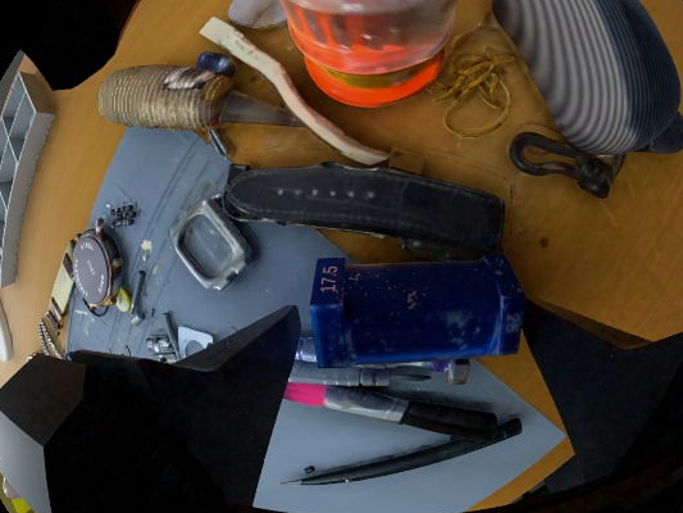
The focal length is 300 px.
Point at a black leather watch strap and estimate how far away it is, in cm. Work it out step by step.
Pixel: (415, 210)
Endpoints: (355, 233), (368, 168)
Size in the image = √((368 - 355)² + (233 - 168)²) = 66 px
Physical size ≈ 2.5 cm
Distance = focal length × physical size / size in the image = 300 × 2.5 / 66 = 11.4 cm
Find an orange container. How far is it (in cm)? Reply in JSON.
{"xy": [388, 27], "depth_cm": 5.2}
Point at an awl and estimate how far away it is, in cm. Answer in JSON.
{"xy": [154, 87], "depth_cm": 7.7}
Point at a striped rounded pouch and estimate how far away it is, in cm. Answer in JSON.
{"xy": [550, 12], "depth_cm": 6.5}
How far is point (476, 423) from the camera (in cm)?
13.4
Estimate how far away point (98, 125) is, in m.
0.10
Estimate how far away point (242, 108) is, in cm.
9.8
